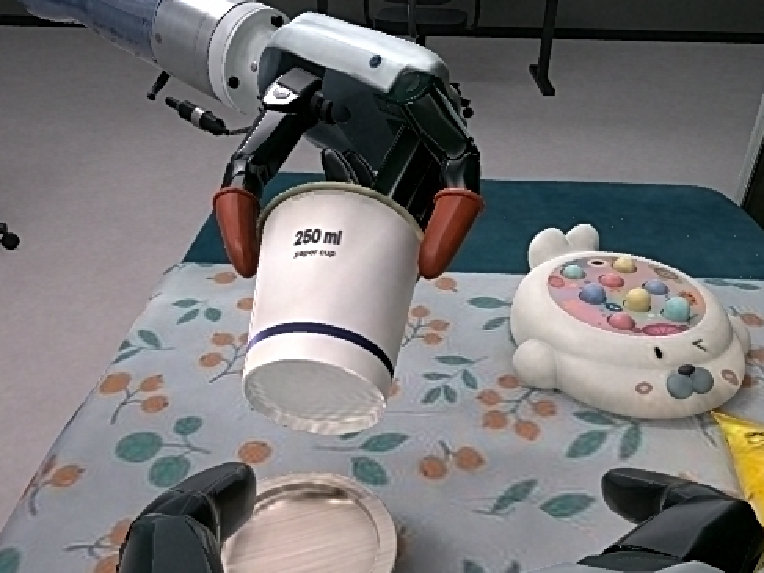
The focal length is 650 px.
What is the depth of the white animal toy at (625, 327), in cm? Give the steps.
Actual span ≈ 20.8 cm
Edge pixels: (516, 290), (745, 368)
Span in the image = √((745 - 516)² + (368 - 290)²) = 242 px
Distance = focal length · actual span / span in the image = 650 · 20.8 / 242 = 55.9 cm
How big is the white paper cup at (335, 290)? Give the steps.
Actual span ≈ 9.8 cm
Edge pixels: (321, 434), (346, 183)
Span in the image = √((346 - 321)² + (434 - 183)²) = 252 px
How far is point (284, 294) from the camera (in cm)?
23.1
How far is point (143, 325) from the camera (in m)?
0.632
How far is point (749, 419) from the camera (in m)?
0.539
